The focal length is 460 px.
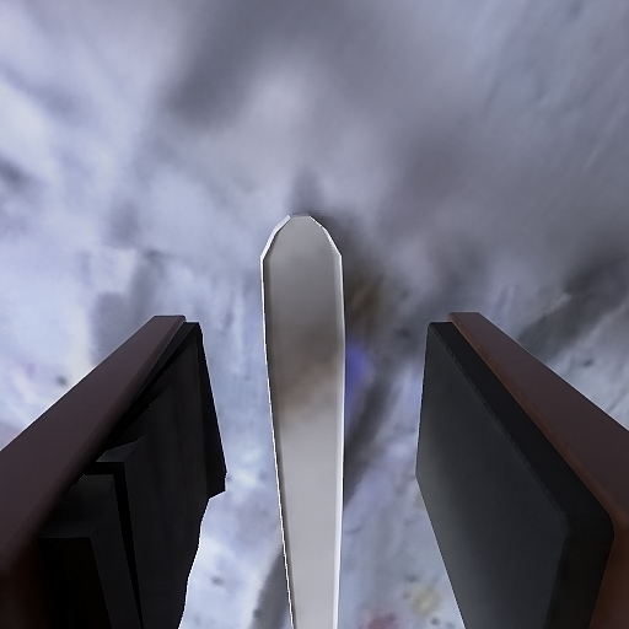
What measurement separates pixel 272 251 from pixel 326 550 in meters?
0.056

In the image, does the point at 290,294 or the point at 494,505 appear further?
the point at 290,294

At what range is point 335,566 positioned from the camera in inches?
3.42

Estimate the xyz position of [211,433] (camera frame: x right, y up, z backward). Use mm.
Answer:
(-14, -17, -64)

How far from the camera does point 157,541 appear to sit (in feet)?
0.137

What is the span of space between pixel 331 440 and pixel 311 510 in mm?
14

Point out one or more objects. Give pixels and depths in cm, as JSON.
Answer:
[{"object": "spoon", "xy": [316, 429], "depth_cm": 7.7}]

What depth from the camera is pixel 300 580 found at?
86 mm

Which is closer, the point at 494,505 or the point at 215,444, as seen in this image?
the point at 494,505

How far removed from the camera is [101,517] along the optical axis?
3.0 centimetres

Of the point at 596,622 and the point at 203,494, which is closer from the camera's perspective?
the point at 596,622

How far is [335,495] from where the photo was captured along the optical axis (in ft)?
0.269

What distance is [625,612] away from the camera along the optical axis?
0.090 ft

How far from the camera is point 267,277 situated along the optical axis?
6.9cm

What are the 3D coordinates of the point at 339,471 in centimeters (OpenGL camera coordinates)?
(0.4, -2.7, -8.1)

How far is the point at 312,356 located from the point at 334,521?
1.28 inches

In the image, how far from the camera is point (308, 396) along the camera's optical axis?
75 millimetres
